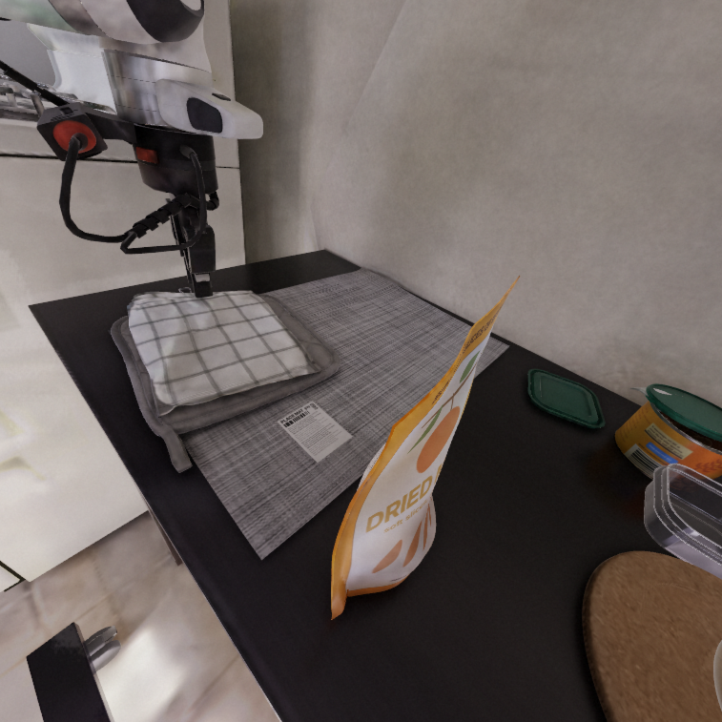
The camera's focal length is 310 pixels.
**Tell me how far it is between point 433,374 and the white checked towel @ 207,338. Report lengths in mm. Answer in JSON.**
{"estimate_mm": 280}

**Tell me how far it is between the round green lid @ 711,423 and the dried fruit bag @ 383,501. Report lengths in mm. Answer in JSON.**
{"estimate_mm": 374}

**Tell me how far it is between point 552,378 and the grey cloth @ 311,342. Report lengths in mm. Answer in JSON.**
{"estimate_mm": 336}

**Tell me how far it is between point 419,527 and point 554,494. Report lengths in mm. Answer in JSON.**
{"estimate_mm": 191}

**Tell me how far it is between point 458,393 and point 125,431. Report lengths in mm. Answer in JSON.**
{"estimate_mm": 285}

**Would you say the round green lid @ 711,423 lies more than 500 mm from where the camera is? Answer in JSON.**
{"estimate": false}

